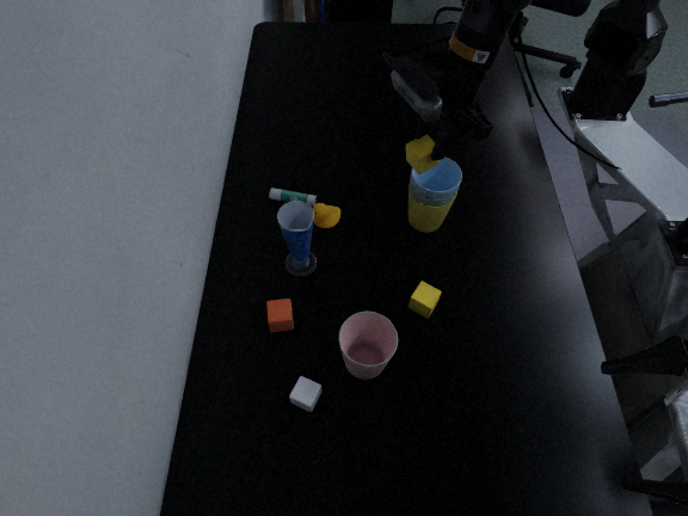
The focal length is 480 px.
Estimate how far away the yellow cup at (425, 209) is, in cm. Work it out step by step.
Real size ≈ 6.2 cm
Edge pixels: (408, 206), (447, 213)
Size in pixels = √((447 − 408)² + (213 − 206)²) = 40 px
Distance = focal length × real size ÷ size in pixels = 480 × 6.2 ÷ 40 = 74.4 cm
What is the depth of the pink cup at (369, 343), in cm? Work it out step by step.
Real size ≈ 8.8 cm
Edge pixels: (359, 312), (379, 373)
Size in pixels = √((379 − 359)² + (373 − 312)²) = 64 px
Distance = focal length × real size ÷ size in pixels = 480 × 8.8 ÷ 64 = 66.0 cm
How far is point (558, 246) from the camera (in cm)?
79.6
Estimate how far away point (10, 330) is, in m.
0.314
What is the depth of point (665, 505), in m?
1.032
